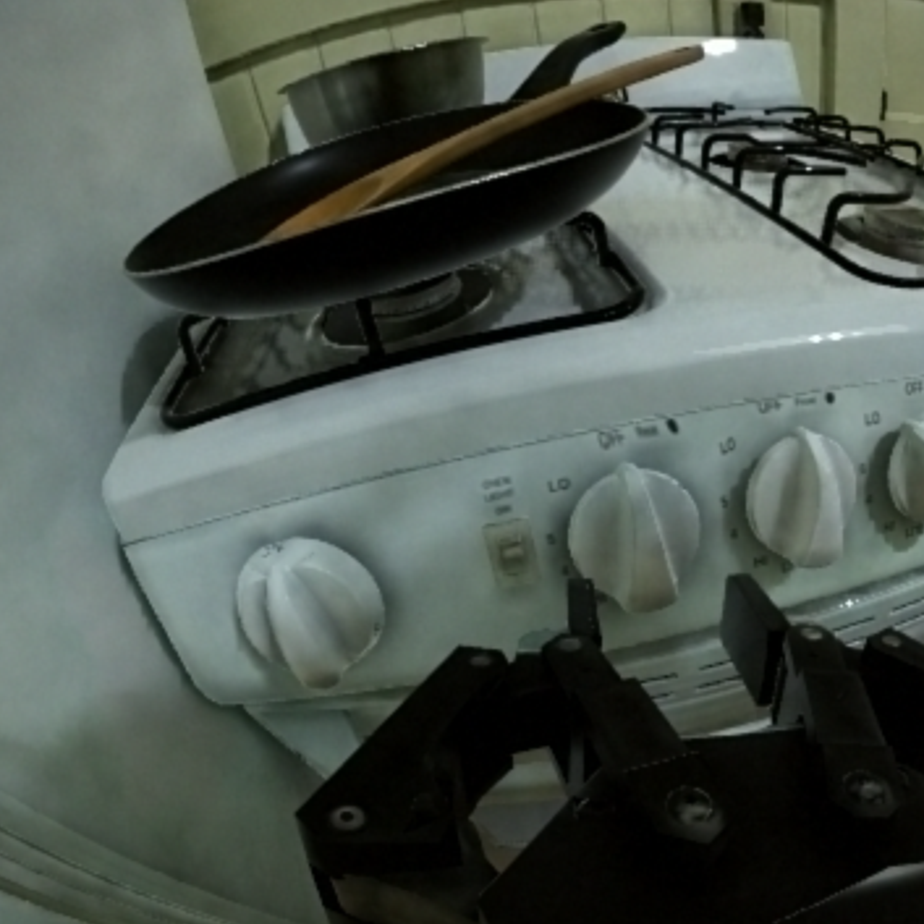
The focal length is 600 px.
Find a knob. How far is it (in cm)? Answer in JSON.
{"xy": [605, 537], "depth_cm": 21.7}
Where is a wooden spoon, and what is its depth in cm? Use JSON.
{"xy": [598, 85], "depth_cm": 26.5}
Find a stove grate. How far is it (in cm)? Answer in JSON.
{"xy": [530, 328], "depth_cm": 22.4}
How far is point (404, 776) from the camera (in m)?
0.085
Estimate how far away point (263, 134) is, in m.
0.542
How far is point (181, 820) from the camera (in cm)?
26.3
